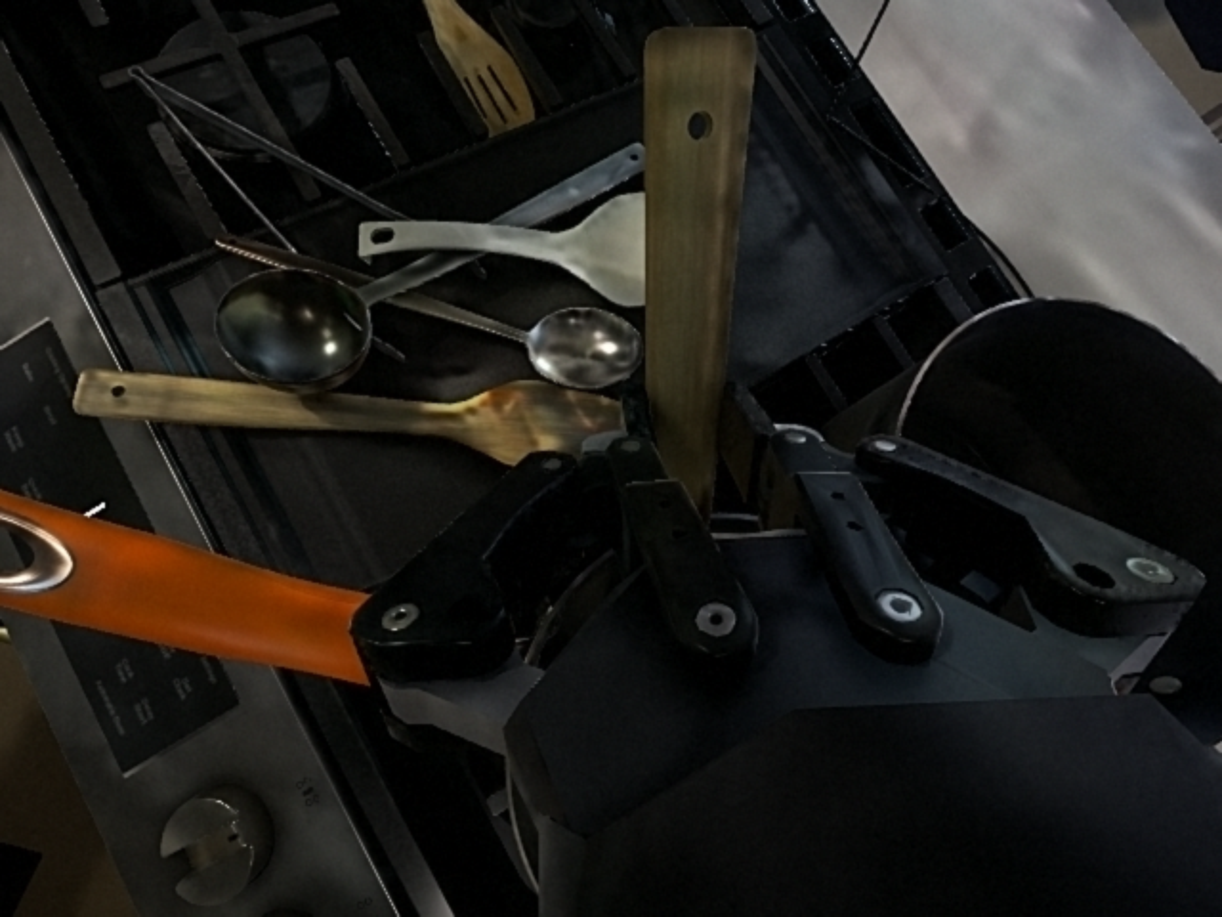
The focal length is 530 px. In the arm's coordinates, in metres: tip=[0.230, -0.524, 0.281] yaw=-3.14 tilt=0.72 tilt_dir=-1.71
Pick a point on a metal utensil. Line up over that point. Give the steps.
Metal utensil: at (302, 314)
Going straight down, the gripper lands at: (594, 498)
Gap right in the image ≈ -0.173 m
Gap up in the image ≈ 0.105 m
Image right, in the arm's axes = (cos(yaw), sin(yaw)) = (cos(-3.14), sin(-3.14)) = (-1.000, -0.002)
Image up, in the arm's axes = (-sin(yaw), cos(yaw)) = (0.002, -1.000)
Move = gap right · image right + gap up · image up = -0.173 · (-1.000, -0.002) + 0.105 · (0.002, -1.000) = (0.173, -0.105) m
New position = tip + move = (0.230, -0.524) + (0.173, -0.105) = (0.403, -0.629) m
Length of the move = √(0.173² + (-0.105)²) = 0.202 m
Lined up already (within 0.02 m)? 0.202 ≥ 0.02, so no
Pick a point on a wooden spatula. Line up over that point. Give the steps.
Wooden spatula: at (501, 409)
Going straight down, the gripper lands at: (594, 498)
Gap right in the image ≈ -0.062 m
Gap up in the image ≈ 0.047 m
Image right, in the arm's axes = (cos(yaw), sin(yaw)) = (cos(-3.14), sin(-3.14)) = (-1.000, -0.002)
Image up, in the arm's axes = (-sin(yaw), cos(yaw)) = (0.002, -1.000)
Move = gap right · image right + gap up · image up = -0.062 · (-1.000, -0.002) + 0.047 · (0.002, -1.000) = (0.062, -0.047) m
New position = tip + move = (0.230, -0.524) + (0.062, -0.047) = (0.292, -0.571) m
Length of the move = √(0.062² + (-0.047)²) = 0.078 m
Lined up already (within 0.02 m)? 0.078 ≥ 0.02, so no
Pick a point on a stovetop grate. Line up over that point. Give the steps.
Stovetop grate: at (94, 243)
Going straight down, the gripper lands at: (594, 498)
Gap right in the image ≈ -0.290 m
Gap up in the image ≈ 0.153 m
Image right, in the arm's axes = (cos(yaw), sin(yaw)) = (cos(-3.14), sin(-3.14)) = (-1.000, -0.002)
Image up, in the arm's axes = (-sin(yaw), cos(yaw)) = (0.002, -1.000)
Move = gap right · image right + gap up · image up = -0.290 · (-1.000, -0.002) + 0.153 · (0.002, -1.000) = (0.290, -0.152) m
New position = tip + move = (0.230, -0.524) + (0.290, -0.152) = (0.520, -0.676) m
Length of the move = √(0.290² + (-0.152)²) = 0.327 m
Lined up already (within 0.02 m)? 0.327 ≥ 0.02, so no
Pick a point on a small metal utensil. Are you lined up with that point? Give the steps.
Small metal utensil: at (611, 342)
Going straight down, the gripper lands at: (594, 498)
Gap right in the image ≈ 0.007 m
Gap up in the image ≈ 0.090 m
Image right, in the arm's axes = (cos(yaw), sin(yaw)) = (cos(-3.14), sin(-3.14)) = (-1.000, -0.002)
Image up, in the arm's axes = (-sin(yaw), cos(yaw)) = (0.002, -1.000)
Move = gap right · image right + gap up · image up = 0.007 · (-1.000, -0.002) + 0.090 · (0.002, -1.000) = (-0.007, -0.090) m
New position = tip + move = (0.230, -0.524) + (-0.007, -0.090) = (0.223, -0.614) m
Length of the move = √((-0.007)² + (-0.090)²) = 0.090 m
Lined up (within 0.02 m)? 0.090 ≥ 0.02, so no
